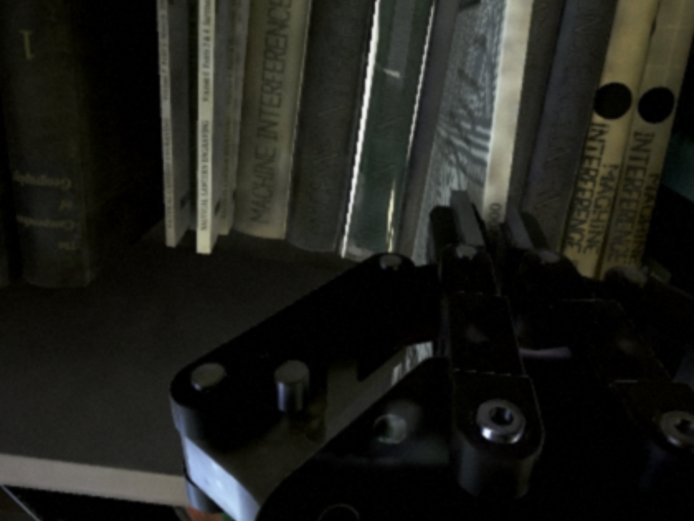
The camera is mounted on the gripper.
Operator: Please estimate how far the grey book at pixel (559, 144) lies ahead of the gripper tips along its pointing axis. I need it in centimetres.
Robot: 21.3 centimetres
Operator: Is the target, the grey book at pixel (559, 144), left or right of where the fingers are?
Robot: right
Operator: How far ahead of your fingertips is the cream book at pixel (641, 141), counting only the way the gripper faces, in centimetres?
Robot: 21.0 centimetres
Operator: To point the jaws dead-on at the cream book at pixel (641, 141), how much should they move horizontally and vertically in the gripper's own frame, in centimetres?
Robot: right by 14.8 centimetres, down by 4.5 centimetres
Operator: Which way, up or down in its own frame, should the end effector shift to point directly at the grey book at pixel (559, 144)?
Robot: down
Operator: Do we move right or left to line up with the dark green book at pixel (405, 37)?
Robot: left
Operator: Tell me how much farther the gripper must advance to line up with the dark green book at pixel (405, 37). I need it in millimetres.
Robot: 215 millimetres
